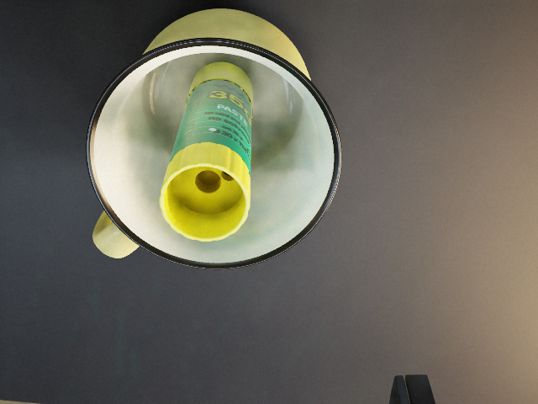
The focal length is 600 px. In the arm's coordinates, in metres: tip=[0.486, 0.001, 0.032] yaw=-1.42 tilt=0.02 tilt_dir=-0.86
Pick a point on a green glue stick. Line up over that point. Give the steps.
Green glue stick: at (217, 150)
Spot straight below the gripper: (218, 197)
Gap right in the image ≈ 0.000 m
Gap up in the image ≈ 0.020 m
Image right, in the arm's axes = (cos(yaw), sin(yaw)) = (cos(-1.42), sin(-1.42)) = (0.150, -0.989)
Image up, in the arm's axes = (-sin(yaw), cos(yaw)) = (0.989, 0.150)
Move = gap right × image right + gap up × image up = 0.000 × (0.150, -0.989) + 0.020 × (0.989, 0.150) = (0.020, 0.003) m
Target = tip + move = (0.486, 0.001) + (0.020, 0.003) = (0.506, 0.004) m
Distance to move = √(0.020² + 0.003²) = 0.02022 m
Already lined up (within 0.02 m)? 0.02022 ≥ 0.02, so no
